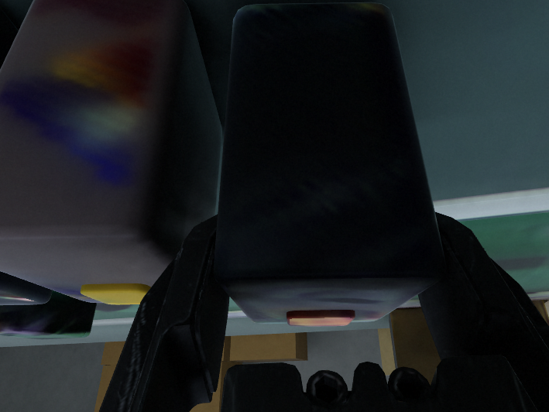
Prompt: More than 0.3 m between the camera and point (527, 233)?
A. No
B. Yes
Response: B.

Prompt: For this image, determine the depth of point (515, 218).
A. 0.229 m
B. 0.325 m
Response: B.

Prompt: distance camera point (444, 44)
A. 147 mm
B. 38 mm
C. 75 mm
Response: A.

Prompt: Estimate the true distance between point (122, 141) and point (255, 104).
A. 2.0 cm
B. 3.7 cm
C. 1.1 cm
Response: B.

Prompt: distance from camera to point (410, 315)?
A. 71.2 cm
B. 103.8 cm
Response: A.

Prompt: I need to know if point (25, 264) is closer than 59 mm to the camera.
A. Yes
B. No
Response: B.

